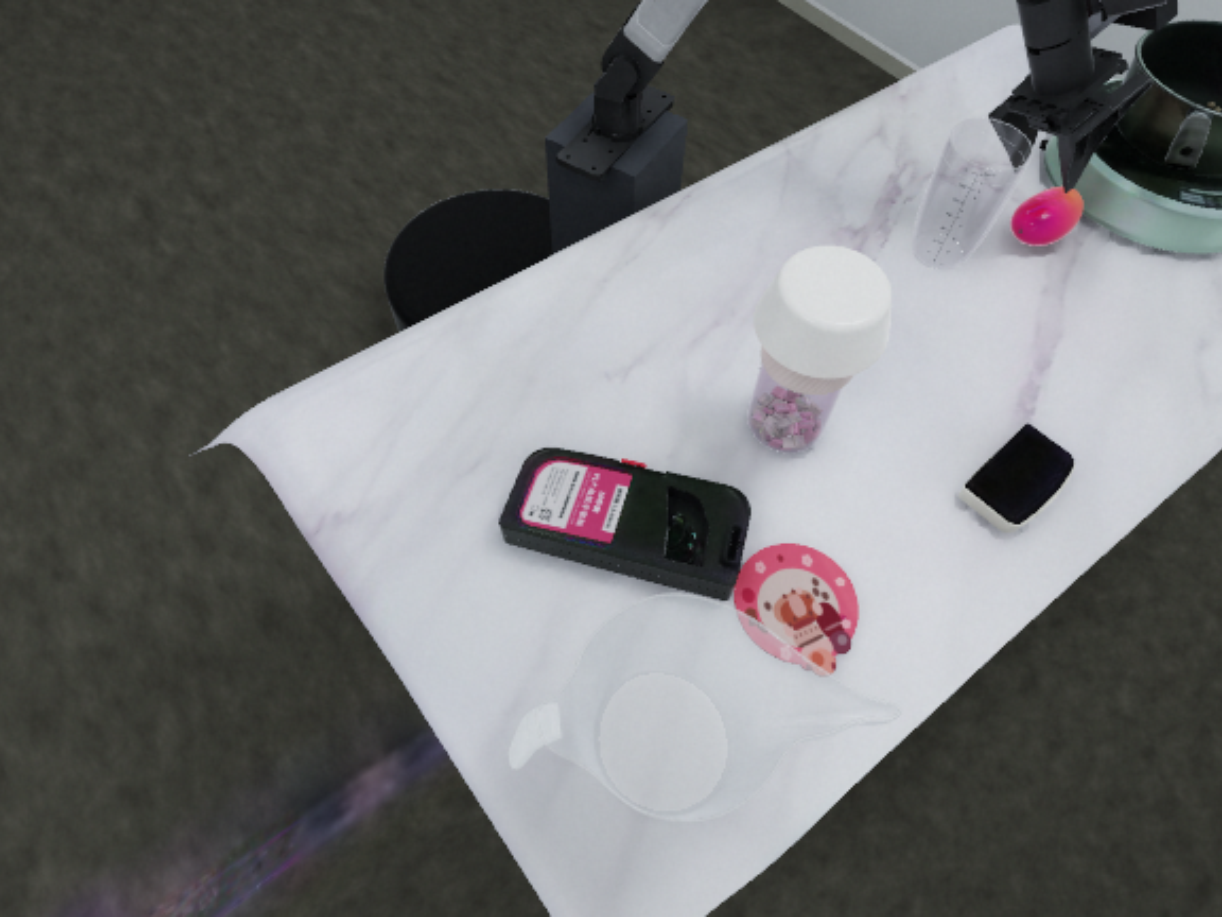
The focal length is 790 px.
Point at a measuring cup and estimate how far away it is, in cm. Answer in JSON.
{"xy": [976, 170], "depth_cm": 81.4}
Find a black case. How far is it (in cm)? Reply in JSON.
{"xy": [694, 548], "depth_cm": 72.4}
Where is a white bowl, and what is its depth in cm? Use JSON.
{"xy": [830, 325], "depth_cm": 62.1}
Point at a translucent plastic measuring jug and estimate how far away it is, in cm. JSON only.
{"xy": [705, 680], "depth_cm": 66.8}
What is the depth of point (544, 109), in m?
2.21
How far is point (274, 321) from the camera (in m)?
1.78
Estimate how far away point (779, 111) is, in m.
2.24
